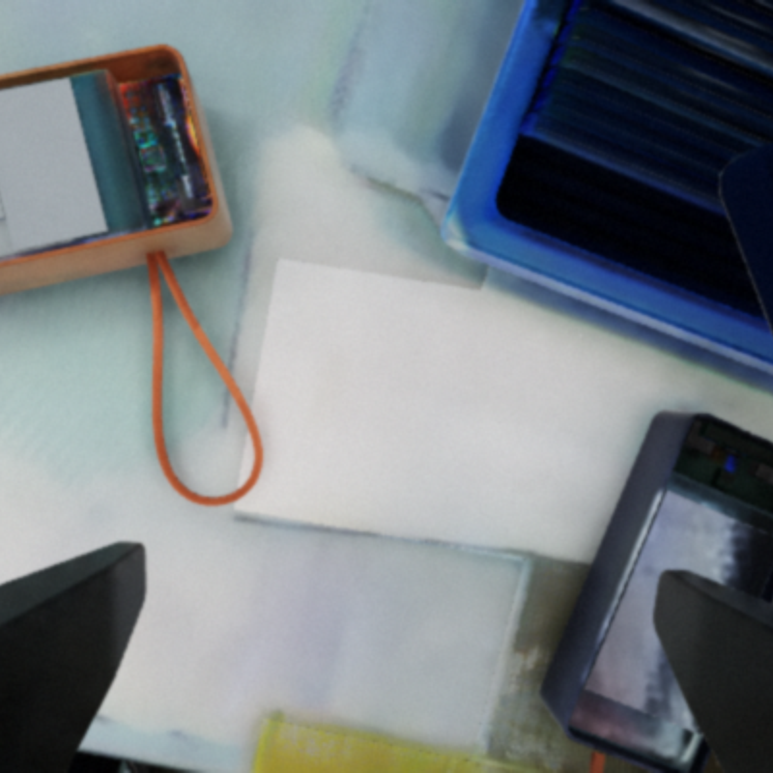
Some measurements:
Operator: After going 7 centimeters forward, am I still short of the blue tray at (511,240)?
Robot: yep
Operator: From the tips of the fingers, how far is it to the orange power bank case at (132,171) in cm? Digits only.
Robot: 19.8
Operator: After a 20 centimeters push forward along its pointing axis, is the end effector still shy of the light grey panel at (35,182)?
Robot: nope
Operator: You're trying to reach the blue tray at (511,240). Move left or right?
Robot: right
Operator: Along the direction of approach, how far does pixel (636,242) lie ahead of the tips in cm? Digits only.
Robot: 18.0
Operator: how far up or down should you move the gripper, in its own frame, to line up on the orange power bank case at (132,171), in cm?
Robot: up: 8.5
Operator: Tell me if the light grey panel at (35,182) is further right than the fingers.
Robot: nope
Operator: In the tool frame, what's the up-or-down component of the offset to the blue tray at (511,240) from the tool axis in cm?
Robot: up: 5.9
